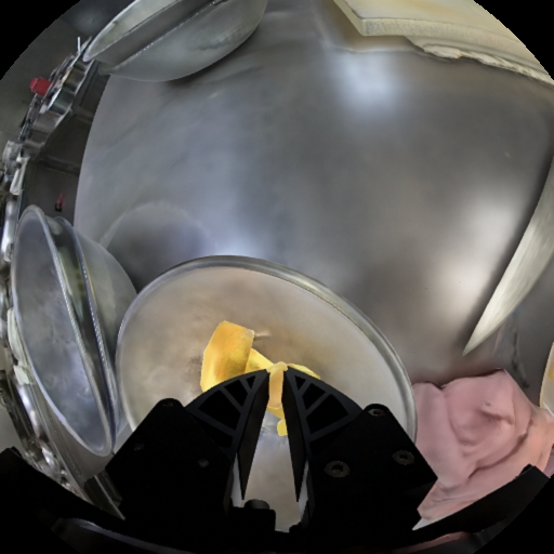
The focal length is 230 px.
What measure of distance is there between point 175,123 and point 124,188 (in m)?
0.090

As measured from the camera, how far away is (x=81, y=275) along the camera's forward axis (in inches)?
4.33

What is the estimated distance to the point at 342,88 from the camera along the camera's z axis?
0.136 meters

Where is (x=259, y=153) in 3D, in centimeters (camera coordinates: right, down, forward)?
(-1.3, -9.3, 15.8)

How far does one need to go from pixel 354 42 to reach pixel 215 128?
15.8 cm

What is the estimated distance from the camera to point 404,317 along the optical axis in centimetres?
12.9

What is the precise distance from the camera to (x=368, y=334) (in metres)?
0.074

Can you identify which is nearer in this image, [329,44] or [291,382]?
[291,382]

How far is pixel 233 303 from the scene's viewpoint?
0.140 m

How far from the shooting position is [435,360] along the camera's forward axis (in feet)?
0.398

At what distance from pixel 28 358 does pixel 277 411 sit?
309 mm

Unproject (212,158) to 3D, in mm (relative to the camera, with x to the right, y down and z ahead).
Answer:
(-53, -97, 170)

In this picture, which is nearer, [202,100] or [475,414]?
[475,414]

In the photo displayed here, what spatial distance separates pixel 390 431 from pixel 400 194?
0.134 m

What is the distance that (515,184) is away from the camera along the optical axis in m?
0.097

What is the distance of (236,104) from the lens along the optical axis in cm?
16.4

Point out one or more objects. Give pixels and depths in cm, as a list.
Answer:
- yellow food chunk (275, 388): 10.4 cm
- steel bowl (62, 342): 20.1 cm
- long knife (538, 252): 8.6 cm

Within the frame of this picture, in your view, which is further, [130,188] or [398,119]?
[130,188]
